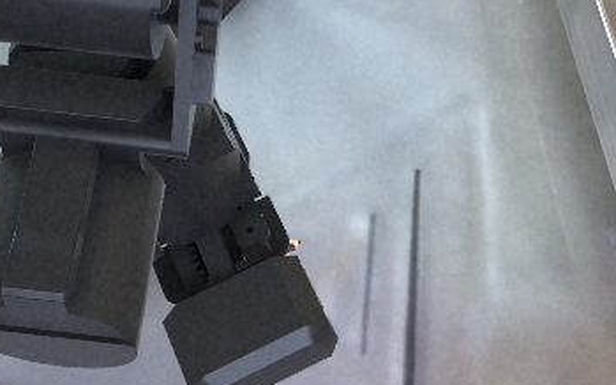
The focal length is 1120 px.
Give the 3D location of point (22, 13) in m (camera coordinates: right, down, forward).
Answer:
(-0.082, -0.051, 0.320)

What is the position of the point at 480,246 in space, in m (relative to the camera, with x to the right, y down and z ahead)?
(0.096, 0.030, 0.620)

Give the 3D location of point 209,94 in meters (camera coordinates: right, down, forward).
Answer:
(-0.030, -0.030, 0.344)

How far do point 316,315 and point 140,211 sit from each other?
10.5cm

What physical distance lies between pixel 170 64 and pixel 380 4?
1.163 feet

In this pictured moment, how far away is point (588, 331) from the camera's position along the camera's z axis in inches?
23.43

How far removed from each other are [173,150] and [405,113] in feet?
1.107

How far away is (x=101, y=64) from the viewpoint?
0.373 m

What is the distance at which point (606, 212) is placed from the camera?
0.641 m

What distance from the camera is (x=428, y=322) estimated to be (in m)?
0.589

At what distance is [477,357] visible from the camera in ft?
1.903

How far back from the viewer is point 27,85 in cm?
34.5

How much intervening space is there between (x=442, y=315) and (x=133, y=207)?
0.896ft

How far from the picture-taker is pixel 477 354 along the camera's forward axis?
0.581 m

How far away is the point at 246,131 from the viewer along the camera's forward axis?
65.1 cm

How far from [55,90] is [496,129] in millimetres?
376

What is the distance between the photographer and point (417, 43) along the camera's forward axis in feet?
2.306

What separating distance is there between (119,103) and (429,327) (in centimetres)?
29.0
